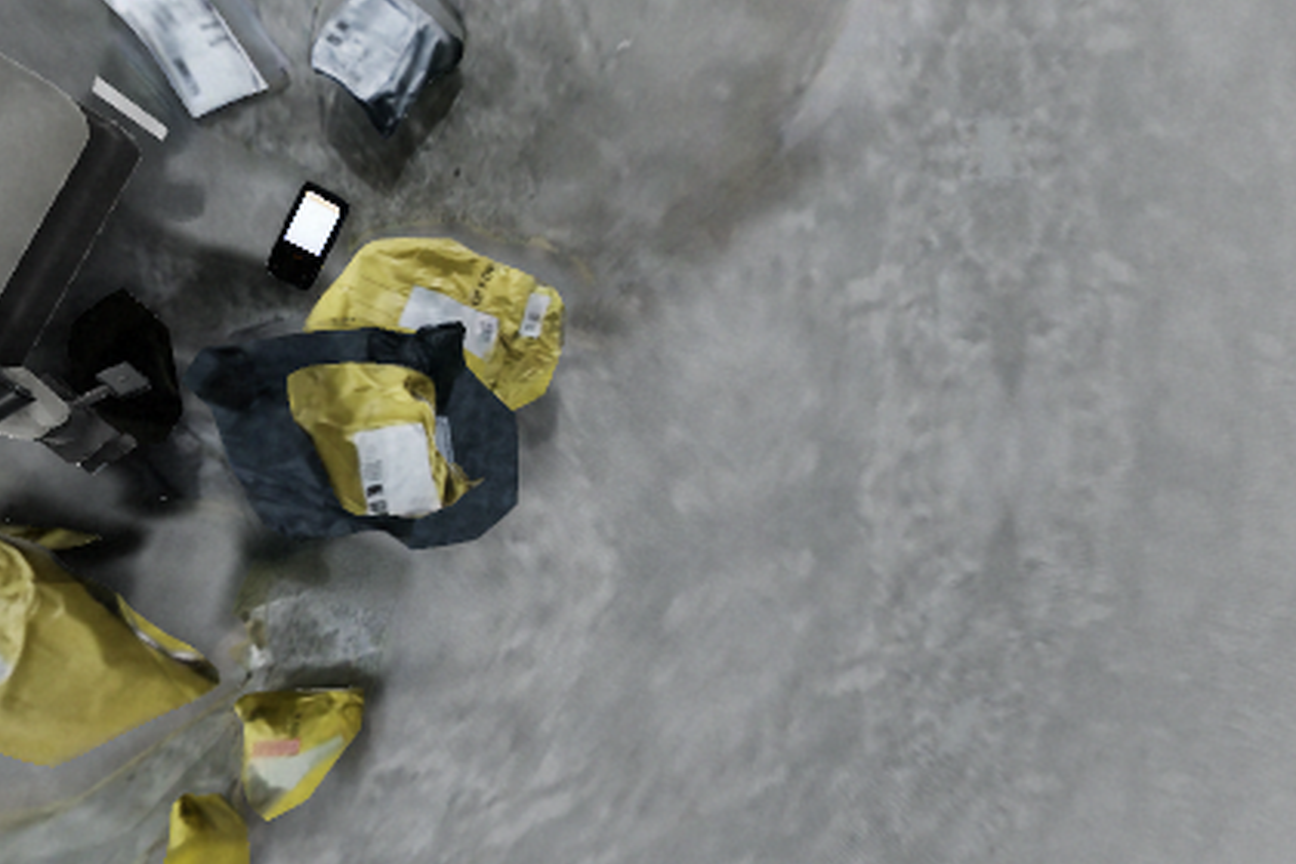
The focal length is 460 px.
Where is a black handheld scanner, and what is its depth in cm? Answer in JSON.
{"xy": [294, 248], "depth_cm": 75.5}
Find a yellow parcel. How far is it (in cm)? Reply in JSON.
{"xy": [393, 433], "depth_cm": 58.9}
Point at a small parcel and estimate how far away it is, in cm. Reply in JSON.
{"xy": [378, 63], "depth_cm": 72.0}
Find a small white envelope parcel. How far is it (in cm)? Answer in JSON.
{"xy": [177, 29], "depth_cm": 68.2}
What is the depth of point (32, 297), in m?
0.620
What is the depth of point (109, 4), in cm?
66.4
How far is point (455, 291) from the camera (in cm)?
77.1
